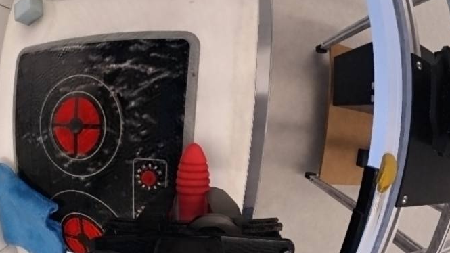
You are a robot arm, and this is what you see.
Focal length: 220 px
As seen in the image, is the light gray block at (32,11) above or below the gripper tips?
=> Above.
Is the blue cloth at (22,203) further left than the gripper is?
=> Yes.
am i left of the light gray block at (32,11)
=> No.
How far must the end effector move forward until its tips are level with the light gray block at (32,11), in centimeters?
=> 1.2 centimeters.
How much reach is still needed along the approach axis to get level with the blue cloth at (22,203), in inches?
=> 0.5 inches.
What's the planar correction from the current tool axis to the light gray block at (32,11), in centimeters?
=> 15.8 centimeters to the left; 17.4 centimeters up.
